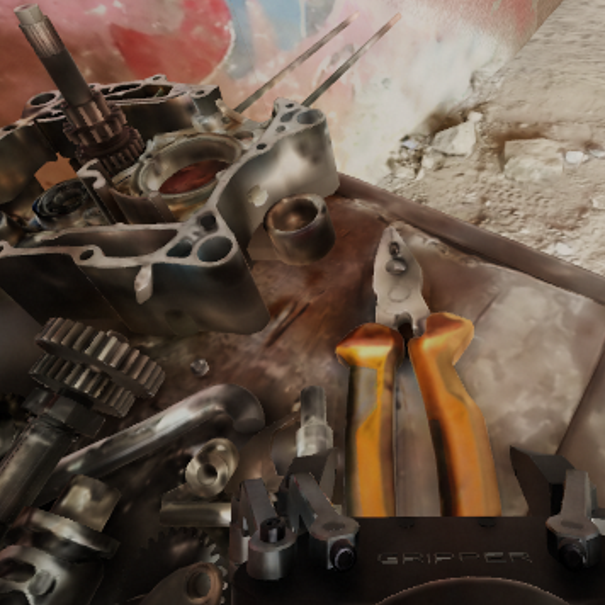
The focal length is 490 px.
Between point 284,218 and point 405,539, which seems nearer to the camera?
point 405,539

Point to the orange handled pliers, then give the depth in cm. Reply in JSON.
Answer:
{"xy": [454, 333], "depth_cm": 24.5}

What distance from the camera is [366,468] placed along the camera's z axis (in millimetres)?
221

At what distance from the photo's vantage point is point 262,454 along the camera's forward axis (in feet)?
0.824

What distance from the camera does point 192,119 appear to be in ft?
1.233

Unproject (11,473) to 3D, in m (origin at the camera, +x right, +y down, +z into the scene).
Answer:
(-0.118, 0.066, 0.245)

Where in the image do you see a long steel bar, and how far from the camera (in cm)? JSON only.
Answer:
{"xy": [167, 429], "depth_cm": 26.2}

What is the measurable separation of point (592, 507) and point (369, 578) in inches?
3.03

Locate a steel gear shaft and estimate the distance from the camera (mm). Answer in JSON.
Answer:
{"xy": [28, 463], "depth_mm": 248}

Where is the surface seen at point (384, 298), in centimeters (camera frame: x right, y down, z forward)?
(4.7, -0.4, 27.5)

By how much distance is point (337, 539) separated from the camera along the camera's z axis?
115 mm

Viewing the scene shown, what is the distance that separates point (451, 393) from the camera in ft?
0.750

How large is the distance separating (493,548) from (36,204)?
15.28 inches

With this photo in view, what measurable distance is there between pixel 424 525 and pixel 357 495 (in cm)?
8.8

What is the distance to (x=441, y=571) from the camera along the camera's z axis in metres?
0.111

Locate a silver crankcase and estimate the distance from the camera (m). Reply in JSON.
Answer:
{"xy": [177, 243], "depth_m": 0.267}

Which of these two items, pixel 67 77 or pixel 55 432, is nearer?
pixel 55 432

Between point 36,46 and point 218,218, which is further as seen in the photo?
point 36,46

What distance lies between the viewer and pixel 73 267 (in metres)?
0.291

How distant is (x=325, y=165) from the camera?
0.336 m

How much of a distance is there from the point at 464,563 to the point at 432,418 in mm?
114
